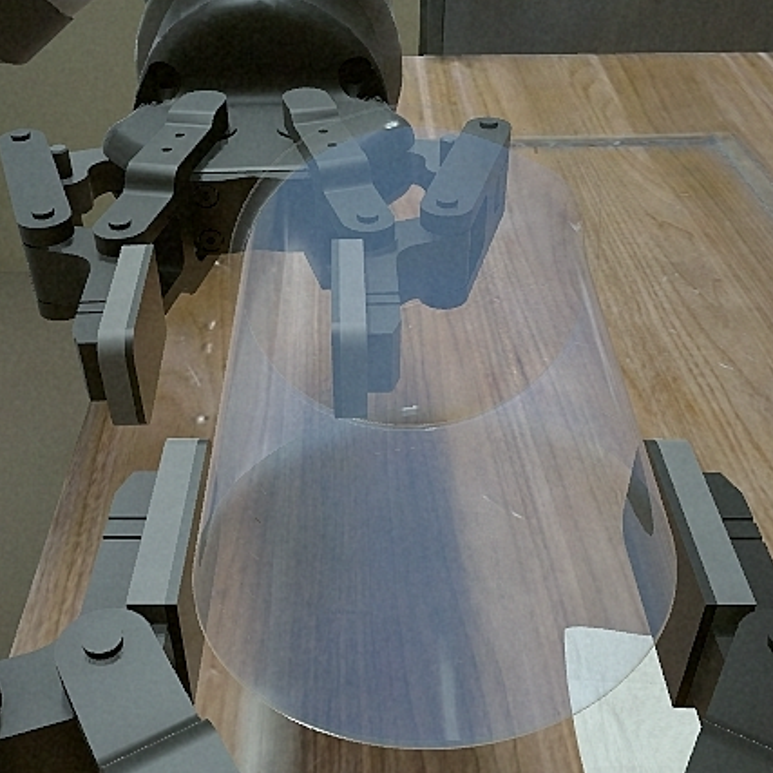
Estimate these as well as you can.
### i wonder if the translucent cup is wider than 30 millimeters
yep

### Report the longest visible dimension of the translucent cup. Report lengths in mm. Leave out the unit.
117

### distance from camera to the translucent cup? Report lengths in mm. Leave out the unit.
134

